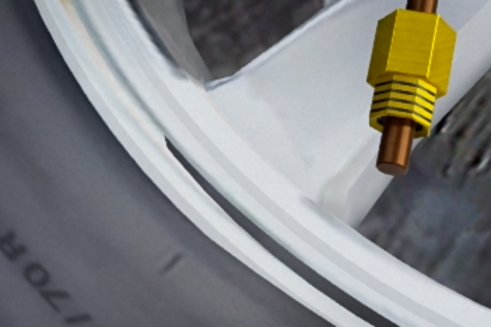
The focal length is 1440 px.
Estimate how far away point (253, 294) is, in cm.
28.9
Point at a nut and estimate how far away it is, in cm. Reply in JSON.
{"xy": [404, 37], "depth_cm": 30.5}
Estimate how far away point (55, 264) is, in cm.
28.4
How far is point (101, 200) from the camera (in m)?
0.295
